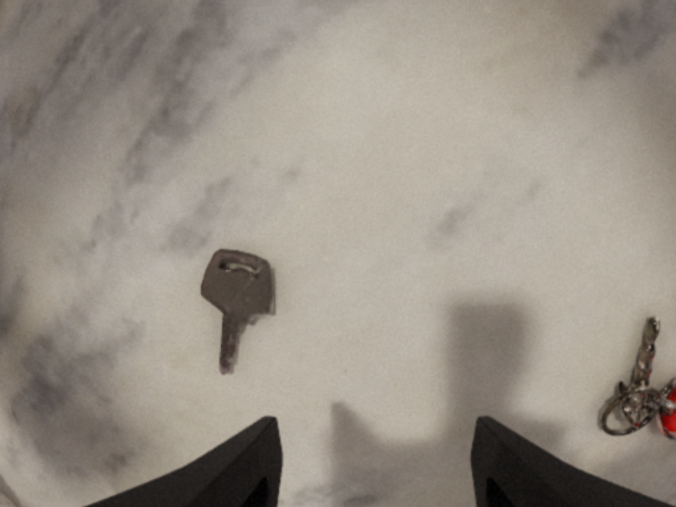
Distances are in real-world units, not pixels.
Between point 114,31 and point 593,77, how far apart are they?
0.152 meters

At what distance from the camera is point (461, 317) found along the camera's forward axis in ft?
0.406

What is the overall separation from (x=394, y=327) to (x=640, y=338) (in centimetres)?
9.8

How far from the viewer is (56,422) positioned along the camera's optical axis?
0.514 ft

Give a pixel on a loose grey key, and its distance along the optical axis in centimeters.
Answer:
(241, 305), 12.5 centimeters

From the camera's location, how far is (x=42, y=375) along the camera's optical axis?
0.485 ft

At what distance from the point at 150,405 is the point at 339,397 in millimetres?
79

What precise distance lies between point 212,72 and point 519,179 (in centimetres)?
9.6

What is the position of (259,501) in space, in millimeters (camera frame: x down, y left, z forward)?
(52, 17, 73)

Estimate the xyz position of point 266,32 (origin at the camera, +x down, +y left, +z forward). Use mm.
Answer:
(-63, 22, 104)

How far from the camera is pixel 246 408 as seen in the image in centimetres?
14.1

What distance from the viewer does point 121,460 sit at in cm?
15.8

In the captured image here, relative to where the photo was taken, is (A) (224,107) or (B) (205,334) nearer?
(A) (224,107)

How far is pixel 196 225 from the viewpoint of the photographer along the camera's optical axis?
122 mm

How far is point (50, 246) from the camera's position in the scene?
5.06 inches

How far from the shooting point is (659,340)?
12.1cm

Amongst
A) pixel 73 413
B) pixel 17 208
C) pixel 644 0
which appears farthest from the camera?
pixel 73 413

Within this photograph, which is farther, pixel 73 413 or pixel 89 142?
pixel 73 413
